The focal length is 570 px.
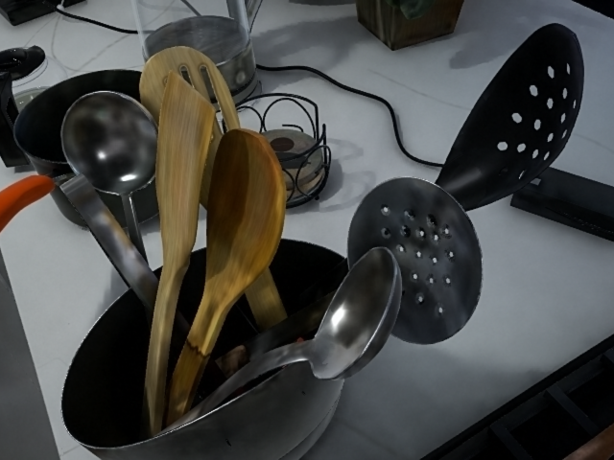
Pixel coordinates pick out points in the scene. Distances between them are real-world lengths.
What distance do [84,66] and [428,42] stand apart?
0.54 metres

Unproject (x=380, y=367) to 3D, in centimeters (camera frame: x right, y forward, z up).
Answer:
(6.4, 50.6, -12.1)

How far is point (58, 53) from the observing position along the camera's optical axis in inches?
36.22

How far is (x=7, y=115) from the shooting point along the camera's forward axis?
660 mm

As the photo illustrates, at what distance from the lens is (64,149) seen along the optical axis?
1.171 ft

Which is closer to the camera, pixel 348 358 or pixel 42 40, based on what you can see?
pixel 348 358

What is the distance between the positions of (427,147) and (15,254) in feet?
1.63

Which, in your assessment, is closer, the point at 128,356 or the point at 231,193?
the point at 231,193

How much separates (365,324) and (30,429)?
92.8 centimetres

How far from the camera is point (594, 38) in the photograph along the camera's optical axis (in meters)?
0.87

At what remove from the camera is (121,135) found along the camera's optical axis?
36.9cm

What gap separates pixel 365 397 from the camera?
48.7 cm

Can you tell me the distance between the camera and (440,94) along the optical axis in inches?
31.04

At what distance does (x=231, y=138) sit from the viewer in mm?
285

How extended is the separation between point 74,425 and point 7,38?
2.779 ft

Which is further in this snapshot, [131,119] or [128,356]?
[128,356]

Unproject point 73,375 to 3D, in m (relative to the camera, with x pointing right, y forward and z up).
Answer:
(-0.149, 0.359, -0.093)
